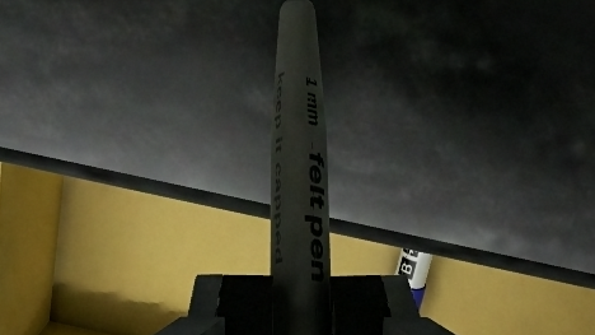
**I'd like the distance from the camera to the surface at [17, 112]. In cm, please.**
22.4 centimetres

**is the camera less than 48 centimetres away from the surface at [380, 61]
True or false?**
true

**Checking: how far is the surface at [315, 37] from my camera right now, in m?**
0.174 metres

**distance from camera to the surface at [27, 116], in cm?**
22.5 centimetres

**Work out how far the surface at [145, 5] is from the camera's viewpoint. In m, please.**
0.212 metres

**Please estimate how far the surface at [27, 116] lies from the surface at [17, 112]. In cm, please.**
0.3 centimetres

